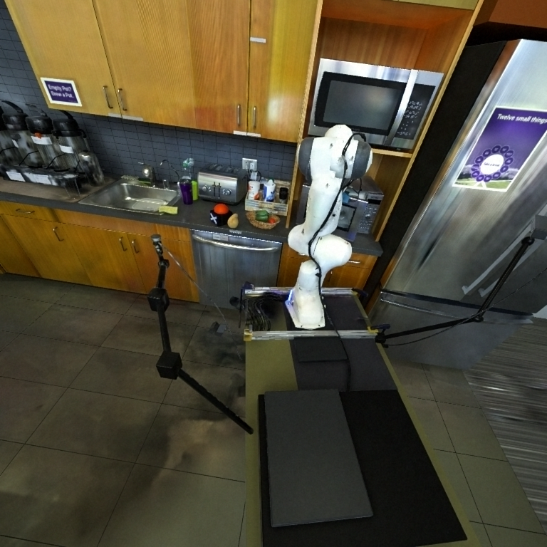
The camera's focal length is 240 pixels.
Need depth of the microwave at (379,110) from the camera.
1.13 metres
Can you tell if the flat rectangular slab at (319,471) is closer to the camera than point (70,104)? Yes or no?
yes
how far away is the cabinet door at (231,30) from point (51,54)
1.00 metres
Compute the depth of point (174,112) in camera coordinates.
1.40 metres
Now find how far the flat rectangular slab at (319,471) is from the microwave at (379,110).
1.42 metres
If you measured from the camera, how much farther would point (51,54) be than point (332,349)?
0.32 metres
